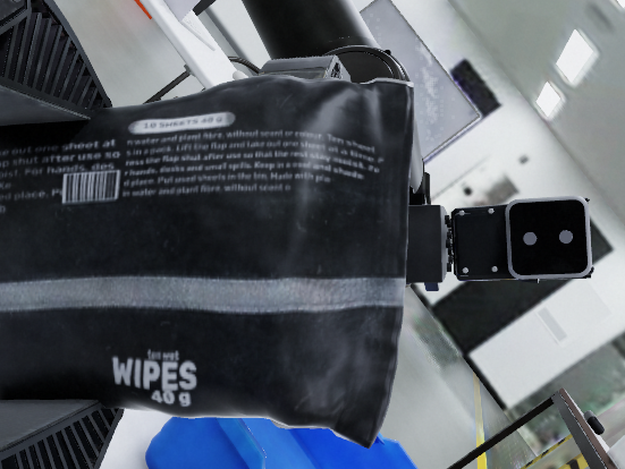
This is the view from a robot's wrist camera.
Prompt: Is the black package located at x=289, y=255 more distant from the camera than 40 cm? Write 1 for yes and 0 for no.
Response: 0

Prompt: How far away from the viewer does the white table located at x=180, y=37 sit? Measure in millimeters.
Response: around 1876 mm

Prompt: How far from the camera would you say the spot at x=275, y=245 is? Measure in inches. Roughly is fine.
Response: around 6 in

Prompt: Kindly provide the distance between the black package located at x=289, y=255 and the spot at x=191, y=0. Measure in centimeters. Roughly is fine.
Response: around 196 cm

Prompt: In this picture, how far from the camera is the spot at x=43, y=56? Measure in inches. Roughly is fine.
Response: around 6 in

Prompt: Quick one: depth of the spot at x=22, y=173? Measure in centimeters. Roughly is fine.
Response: around 17 cm

